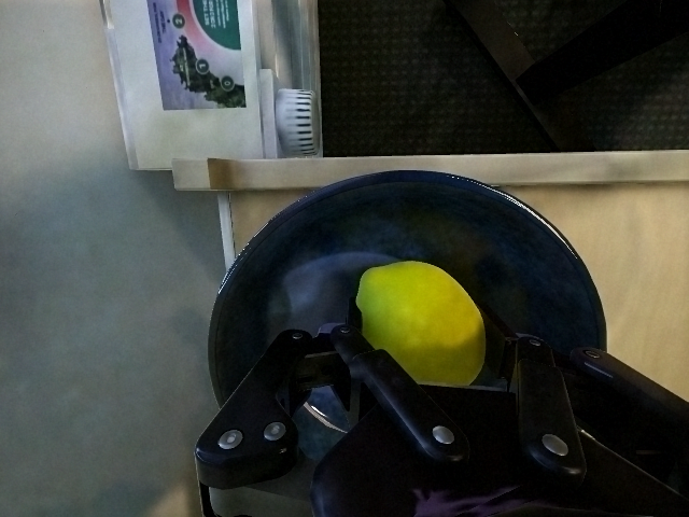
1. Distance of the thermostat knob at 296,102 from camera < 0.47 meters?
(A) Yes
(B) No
A
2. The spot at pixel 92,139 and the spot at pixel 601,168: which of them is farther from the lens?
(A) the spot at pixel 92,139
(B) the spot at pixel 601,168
A
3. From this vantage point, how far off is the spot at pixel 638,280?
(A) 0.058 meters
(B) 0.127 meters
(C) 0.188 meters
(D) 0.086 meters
C
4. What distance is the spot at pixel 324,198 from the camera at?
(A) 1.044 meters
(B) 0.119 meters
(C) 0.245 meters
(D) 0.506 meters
B
